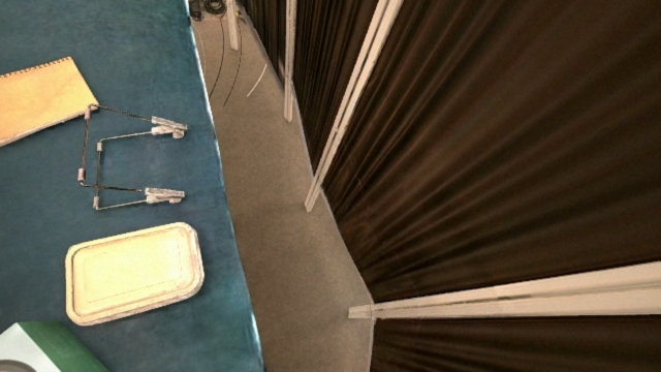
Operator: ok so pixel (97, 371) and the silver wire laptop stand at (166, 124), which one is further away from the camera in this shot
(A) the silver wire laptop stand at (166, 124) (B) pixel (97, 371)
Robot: (A)
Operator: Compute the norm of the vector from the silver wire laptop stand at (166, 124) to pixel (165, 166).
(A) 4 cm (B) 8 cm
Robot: (B)
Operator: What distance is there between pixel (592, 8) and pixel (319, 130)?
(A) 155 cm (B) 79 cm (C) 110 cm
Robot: (B)
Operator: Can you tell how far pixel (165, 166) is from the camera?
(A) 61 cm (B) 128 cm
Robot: (A)
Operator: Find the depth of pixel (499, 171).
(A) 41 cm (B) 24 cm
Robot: (A)
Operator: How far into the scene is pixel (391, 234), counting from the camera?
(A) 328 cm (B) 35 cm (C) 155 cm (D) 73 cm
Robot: (D)
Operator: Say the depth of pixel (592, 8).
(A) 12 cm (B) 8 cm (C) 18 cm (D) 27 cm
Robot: (D)
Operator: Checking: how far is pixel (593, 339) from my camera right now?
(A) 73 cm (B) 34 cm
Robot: (B)
